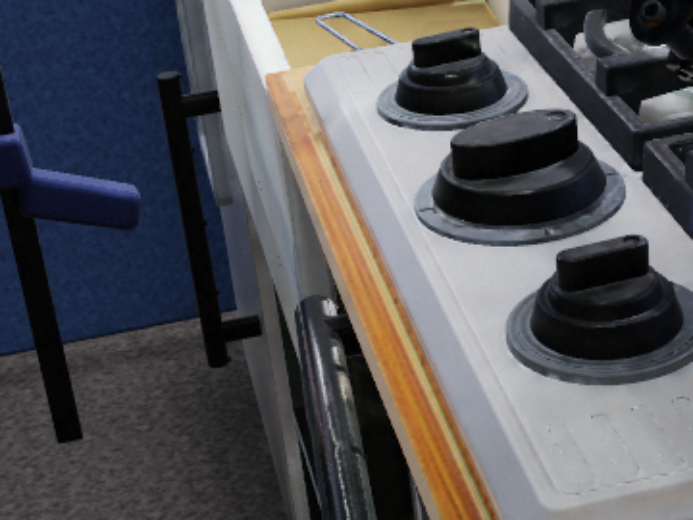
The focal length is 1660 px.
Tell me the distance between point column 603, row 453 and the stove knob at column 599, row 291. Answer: Just about 4.7 centimetres.
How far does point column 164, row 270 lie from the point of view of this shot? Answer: 146.8 centimetres from the camera.
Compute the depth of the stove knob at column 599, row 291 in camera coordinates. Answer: Looks like 38.3 centimetres.
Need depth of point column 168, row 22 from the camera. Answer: That's 136.9 centimetres.
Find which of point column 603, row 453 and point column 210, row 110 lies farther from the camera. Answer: Point column 210, row 110 is further away.
